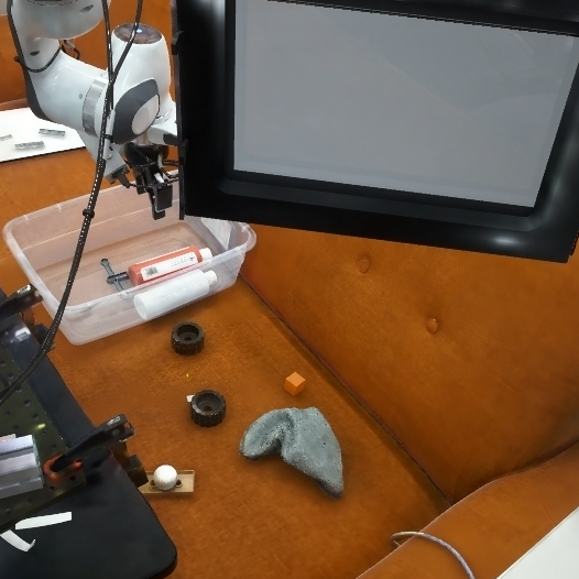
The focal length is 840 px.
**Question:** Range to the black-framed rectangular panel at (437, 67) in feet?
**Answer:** 2 ft

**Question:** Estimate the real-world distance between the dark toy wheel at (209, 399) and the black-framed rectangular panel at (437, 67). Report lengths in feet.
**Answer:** 3 ft

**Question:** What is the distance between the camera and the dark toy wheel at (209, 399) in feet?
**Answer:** 5 ft

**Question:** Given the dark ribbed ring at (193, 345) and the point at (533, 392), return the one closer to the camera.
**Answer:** the point at (533, 392)

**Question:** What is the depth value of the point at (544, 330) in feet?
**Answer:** 4 ft

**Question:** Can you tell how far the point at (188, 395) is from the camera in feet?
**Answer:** 5 ft

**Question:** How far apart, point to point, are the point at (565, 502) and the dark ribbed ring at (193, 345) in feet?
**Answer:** 2 ft

